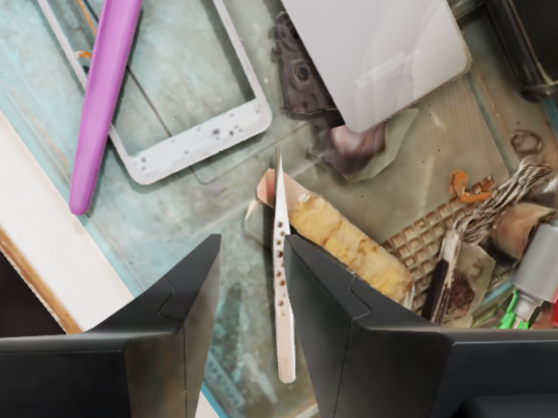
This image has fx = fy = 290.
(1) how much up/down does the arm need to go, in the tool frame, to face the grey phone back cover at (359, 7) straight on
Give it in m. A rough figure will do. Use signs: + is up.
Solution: +0.09
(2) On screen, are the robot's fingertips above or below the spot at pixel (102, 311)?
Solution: Above.
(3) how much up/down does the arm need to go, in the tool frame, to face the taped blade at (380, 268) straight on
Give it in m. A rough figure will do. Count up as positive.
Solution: -0.04
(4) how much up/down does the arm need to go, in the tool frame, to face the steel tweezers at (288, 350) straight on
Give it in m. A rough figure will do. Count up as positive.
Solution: -0.08
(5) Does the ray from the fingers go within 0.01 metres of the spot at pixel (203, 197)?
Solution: No.
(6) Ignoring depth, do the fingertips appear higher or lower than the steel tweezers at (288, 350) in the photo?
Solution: Higher.
